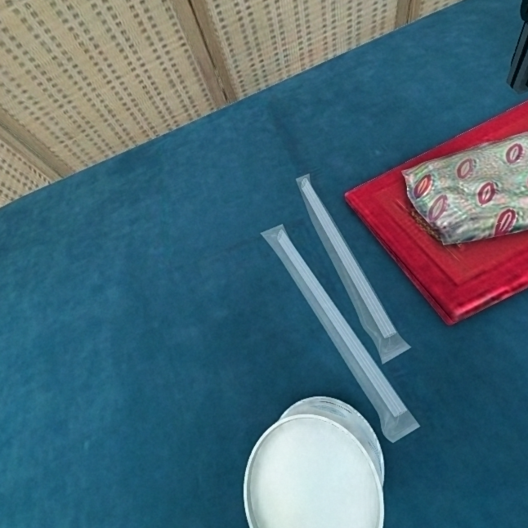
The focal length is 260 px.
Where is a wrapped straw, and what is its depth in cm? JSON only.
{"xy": [395, 413], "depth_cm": 18.1}
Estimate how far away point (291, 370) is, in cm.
21.8
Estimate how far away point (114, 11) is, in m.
0.507
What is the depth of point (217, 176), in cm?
34.2
